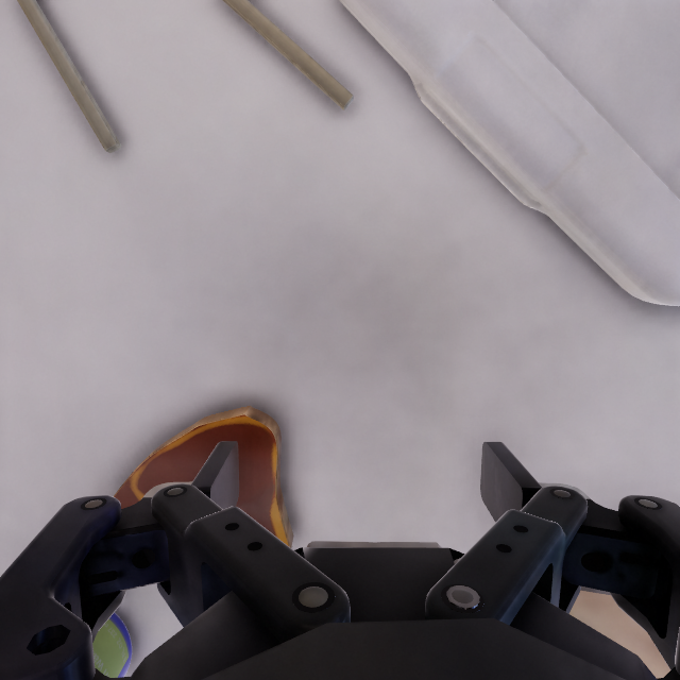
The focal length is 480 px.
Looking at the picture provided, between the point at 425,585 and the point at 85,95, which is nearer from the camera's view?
the point at 425,585

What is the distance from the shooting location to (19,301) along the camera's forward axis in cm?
18.8

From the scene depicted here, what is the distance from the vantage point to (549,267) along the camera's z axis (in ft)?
0.60

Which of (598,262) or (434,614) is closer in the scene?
(434,614)

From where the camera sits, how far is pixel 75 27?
171 millimetres

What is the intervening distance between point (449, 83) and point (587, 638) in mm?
158

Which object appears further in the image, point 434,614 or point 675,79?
point 675,79

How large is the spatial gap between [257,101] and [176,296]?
7.9cm

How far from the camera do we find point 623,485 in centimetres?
19.7

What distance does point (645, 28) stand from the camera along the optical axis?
0.16 meters

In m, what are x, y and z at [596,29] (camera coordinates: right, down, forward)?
(0.086, -0.104, 0.160)

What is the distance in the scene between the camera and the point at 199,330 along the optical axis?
189 mm

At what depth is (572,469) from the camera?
0.20 m

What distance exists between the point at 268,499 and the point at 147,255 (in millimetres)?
106

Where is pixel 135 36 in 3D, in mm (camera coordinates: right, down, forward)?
(-73, -109, 171)

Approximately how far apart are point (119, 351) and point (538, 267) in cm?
16.7

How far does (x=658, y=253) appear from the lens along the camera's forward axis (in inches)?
6.59
